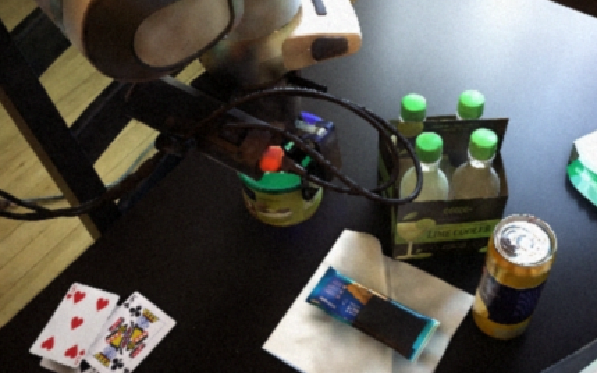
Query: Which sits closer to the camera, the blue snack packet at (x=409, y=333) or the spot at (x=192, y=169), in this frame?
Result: The blue snack packet at (x=409, y=333) is closest.
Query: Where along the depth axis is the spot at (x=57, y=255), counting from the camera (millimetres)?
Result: Around 1717 millimetres.
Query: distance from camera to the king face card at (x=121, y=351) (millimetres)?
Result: 740 millimetres or so.
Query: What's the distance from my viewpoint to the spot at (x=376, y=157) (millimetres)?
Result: 873 millimetres, roughly.
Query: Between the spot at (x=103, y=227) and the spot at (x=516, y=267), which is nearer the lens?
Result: I'd say the spot at (x=516, y=267).
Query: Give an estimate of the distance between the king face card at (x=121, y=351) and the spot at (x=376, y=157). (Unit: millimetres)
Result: ~372 millimetres
